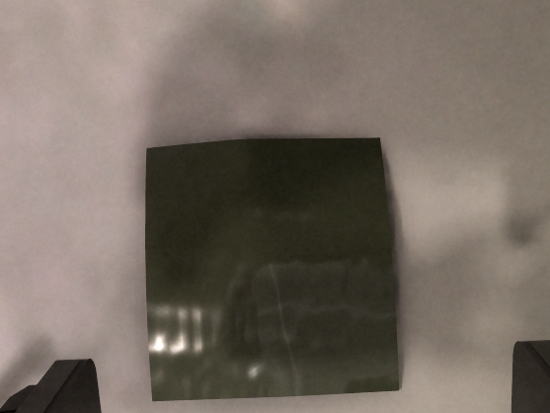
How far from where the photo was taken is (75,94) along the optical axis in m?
0.213

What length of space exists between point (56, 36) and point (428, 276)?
0.132 meters

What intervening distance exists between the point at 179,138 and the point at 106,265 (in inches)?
1.68

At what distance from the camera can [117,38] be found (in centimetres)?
21.6

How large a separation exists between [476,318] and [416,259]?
0.023 m

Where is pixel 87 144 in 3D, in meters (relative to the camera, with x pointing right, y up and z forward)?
(-0.055, 0.018, 0.209)

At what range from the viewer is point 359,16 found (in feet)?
0.704

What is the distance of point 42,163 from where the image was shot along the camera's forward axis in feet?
0.684

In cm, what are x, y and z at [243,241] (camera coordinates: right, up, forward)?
(-0.9, -1.0, 19.1)

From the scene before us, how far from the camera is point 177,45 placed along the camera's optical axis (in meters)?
0.215

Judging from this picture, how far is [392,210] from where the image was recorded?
0.202 metres

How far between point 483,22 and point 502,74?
17 millimetres

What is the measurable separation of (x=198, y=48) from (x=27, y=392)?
118 millimetres

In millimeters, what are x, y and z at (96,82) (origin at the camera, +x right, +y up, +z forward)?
(-54, 37, 213)

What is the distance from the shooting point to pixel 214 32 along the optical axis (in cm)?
21.5

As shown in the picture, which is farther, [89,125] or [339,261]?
[89,125]

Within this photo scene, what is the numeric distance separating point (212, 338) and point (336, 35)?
0.318 ft

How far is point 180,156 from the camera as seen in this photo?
0.202 m

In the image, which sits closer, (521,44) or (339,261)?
(339,261)

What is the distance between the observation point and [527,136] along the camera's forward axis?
20.5 cm
